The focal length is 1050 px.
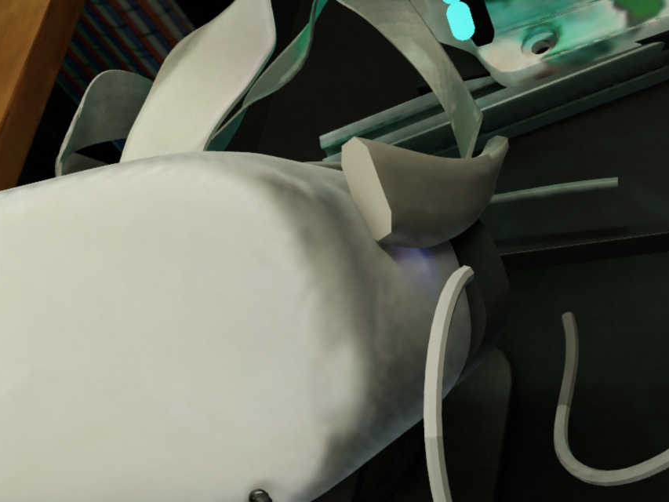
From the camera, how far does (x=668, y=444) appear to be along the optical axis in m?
0.377

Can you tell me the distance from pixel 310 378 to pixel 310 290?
1.9 centimetres

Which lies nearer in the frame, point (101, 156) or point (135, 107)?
point (135, 107)

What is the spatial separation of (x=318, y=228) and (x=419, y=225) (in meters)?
0.044

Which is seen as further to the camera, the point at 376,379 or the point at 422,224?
the point at 422,224

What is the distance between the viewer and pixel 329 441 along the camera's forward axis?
230 millimetres

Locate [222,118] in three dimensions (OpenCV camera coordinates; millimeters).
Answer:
(-34, -40, 314)

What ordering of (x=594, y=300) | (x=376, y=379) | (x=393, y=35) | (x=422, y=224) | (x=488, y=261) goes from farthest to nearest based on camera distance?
(x=594, y=300)
(x=393, y=35)
(x=488, y=261)
(x=422, y=224)
(x=376, y=379)

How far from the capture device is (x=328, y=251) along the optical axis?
231mm

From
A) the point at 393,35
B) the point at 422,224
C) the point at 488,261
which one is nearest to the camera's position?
the point at 422,224

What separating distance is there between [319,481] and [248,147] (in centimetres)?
37.8

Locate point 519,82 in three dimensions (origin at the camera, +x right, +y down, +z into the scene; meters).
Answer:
(0.082, -0.074, 0.462)

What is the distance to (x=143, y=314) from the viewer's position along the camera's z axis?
0.241m

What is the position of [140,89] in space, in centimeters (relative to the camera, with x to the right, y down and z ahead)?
(-7.0, -5.9, 38.1)

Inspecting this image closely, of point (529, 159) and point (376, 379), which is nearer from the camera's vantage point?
point (376, 379)

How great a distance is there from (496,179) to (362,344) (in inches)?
4.71

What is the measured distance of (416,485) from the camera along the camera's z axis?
0.410 meters

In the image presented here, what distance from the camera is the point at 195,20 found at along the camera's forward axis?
0.873 meters

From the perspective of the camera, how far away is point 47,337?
0.254m

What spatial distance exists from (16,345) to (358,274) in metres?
0.089

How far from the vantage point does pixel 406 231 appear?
26.0 cm

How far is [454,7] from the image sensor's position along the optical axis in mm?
459

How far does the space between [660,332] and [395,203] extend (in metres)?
0.191
